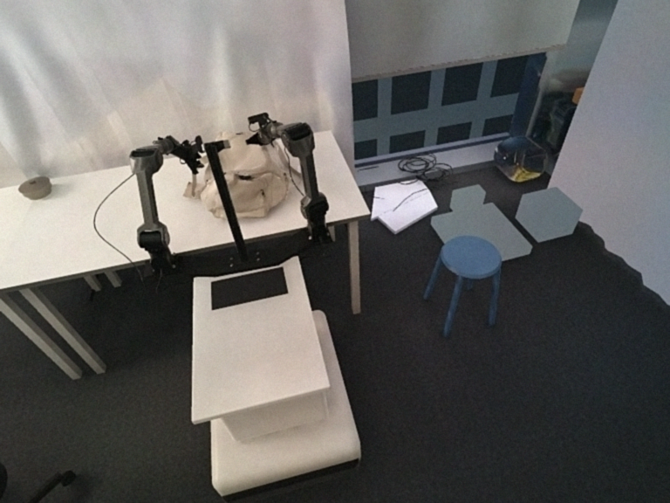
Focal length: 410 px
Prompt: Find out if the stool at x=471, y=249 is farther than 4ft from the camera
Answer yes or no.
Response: Yes.

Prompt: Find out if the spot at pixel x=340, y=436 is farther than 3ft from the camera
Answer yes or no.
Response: Yes.

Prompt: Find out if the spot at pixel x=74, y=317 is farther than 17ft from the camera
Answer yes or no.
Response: No.

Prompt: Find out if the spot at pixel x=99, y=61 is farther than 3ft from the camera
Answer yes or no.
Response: Yes.

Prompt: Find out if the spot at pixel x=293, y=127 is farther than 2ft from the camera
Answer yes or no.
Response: Yes.

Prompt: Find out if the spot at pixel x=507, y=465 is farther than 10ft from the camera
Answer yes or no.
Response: No.

